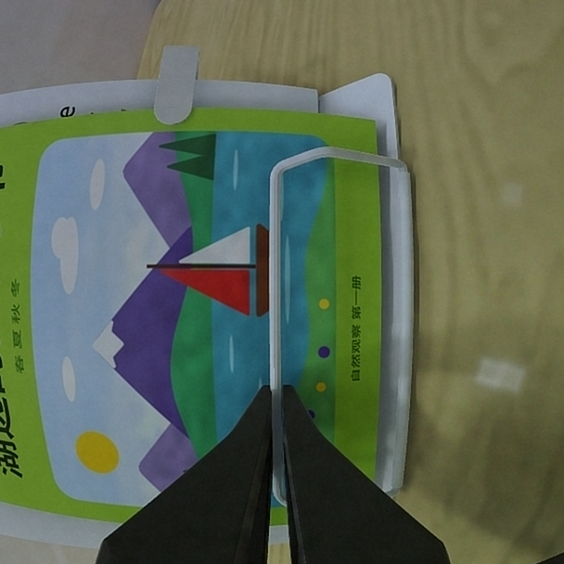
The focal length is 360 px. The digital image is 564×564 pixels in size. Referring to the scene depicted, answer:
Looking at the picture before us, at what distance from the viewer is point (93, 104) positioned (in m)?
0.124

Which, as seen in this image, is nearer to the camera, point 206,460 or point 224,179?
point 206,460

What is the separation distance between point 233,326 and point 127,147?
70 millimetres

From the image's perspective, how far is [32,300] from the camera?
104 millimetres

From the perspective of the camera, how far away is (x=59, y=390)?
0.105 m

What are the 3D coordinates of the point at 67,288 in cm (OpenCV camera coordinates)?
(-7.1, 0.2, 10.6)

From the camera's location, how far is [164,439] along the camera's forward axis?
109 millimetres

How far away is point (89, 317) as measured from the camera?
0.351 ft

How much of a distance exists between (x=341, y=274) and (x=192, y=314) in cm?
5.0

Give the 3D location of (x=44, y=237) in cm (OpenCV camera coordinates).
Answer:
(-8.1, -1.5, 10.5)

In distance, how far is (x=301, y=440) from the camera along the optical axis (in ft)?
0.233

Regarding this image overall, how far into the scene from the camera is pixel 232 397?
0.369 feet

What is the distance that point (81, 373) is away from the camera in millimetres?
106

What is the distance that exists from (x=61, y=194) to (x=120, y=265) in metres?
0.034

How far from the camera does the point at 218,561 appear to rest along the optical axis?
3.6cm

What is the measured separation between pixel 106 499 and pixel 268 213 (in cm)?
11.8

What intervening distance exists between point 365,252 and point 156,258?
6.8 cm

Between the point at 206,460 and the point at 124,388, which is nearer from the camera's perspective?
the point at 206,460

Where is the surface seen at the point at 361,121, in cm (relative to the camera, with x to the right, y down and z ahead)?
(2.8, -5.8, 11.9)

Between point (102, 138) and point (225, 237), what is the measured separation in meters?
0.057
